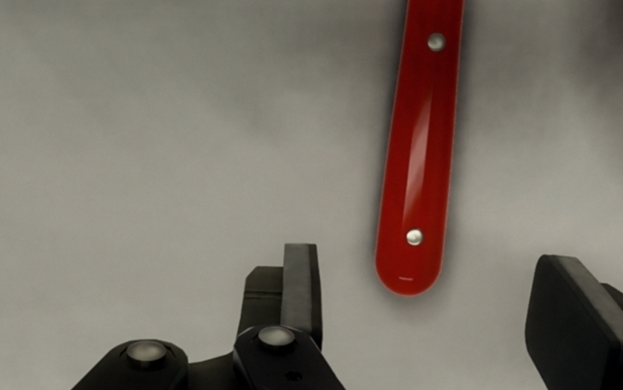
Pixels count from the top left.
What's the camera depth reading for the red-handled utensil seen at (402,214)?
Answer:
213 mm from the camera.
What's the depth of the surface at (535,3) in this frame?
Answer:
Roughly 220 mm from the viewpoint.
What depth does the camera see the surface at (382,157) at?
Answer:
I'd estimate 223 mm.
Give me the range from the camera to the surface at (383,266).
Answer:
Roughly 215 mm from the viewpoint.
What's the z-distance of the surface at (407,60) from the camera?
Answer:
That's 211 mm.
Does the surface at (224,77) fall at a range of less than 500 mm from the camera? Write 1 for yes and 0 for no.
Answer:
1
